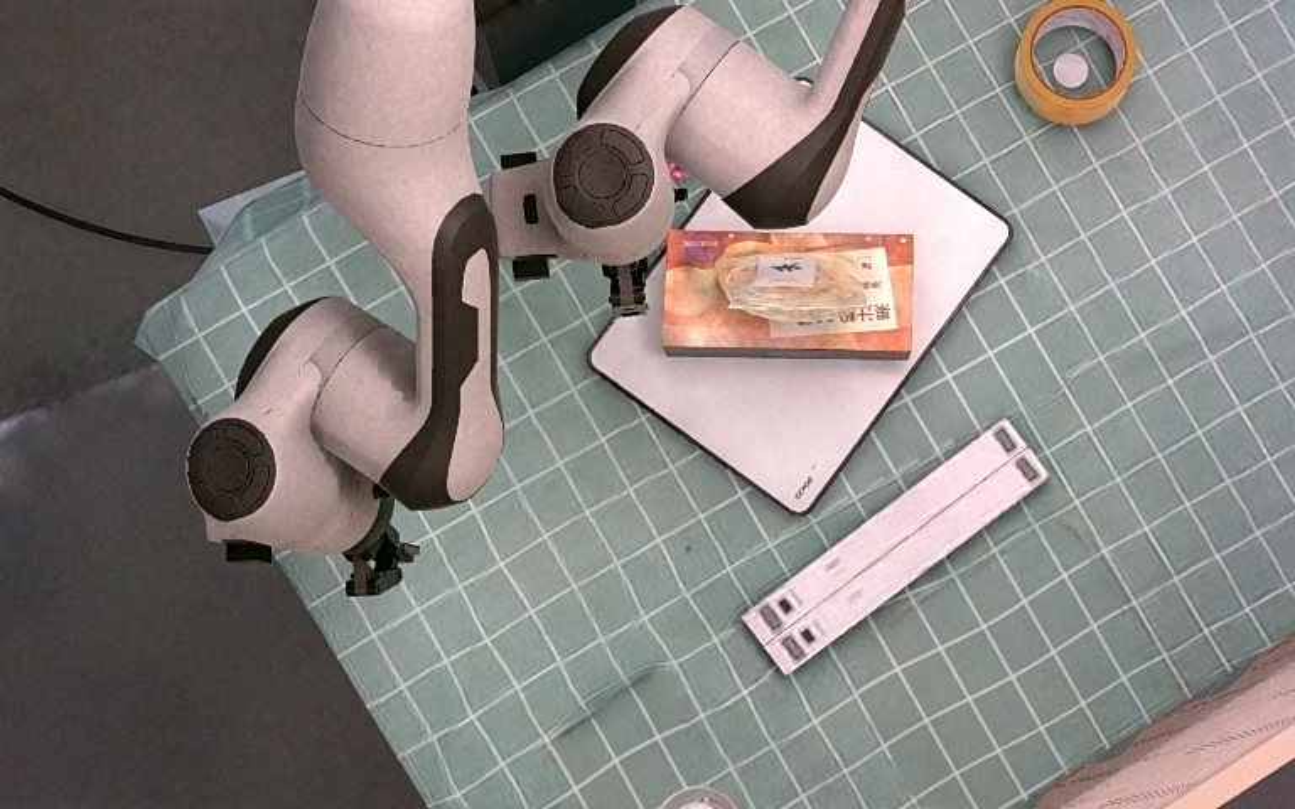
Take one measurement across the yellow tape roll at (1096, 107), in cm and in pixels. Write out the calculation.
Real span ≈ 9.7 cm
Opposite edges: (1015, 62), (1136, 62)
Span in pixels = 1136 - 1015 = 121 px
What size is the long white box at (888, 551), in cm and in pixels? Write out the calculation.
Real span ≈ 26.5 cm
Opposite edges: (763, 646), (1026, 447)
Span in pixels = sqrt((1026 - 763)^2 + (646 - 447)^2) = 330 px
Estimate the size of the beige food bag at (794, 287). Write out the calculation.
Real span ≈ 11.0 cm
Opposite edges: (721, 287), (862, 287)
Span in pixels = 862 - 721 = 141 px
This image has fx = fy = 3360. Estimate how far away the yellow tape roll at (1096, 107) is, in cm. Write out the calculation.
Depth = focal length * real span / span in pixels = 3360 * 9.7 / 121 = 269.4 cm
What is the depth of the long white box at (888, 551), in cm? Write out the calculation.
Depth = focal length * real span / span in pixels = 3360 * 26.5 / 330 = 269.8 cm
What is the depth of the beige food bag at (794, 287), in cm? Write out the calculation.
Depth = focal length * real span / span in pixels = 3360 * 11.0 / 141 = 262.1 cm
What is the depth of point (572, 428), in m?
2.738
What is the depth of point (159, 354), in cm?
275.7
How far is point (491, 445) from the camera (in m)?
2.308
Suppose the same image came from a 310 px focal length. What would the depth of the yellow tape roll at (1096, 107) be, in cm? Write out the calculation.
Depth = focal length * real span / span in pixels = 310 * 9.7 / 121 = 24.9 cm
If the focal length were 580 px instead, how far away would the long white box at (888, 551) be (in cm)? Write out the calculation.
Depth = focal length * real span / span in pixels = 580 * 26.5 / 330 = 46.6 cm
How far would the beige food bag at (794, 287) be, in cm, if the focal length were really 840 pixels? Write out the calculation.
Depth = focal length * real span / span in pixels = 840 * 11.0 / 141 = 65.5 cm
